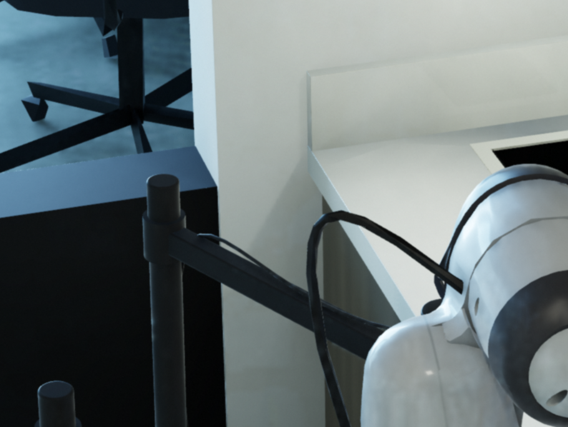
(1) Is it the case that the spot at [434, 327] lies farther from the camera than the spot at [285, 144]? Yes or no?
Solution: no
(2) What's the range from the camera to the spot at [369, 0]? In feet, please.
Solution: around 10.4 ft
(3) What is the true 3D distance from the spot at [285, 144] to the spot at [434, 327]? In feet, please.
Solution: around 5.2 ft
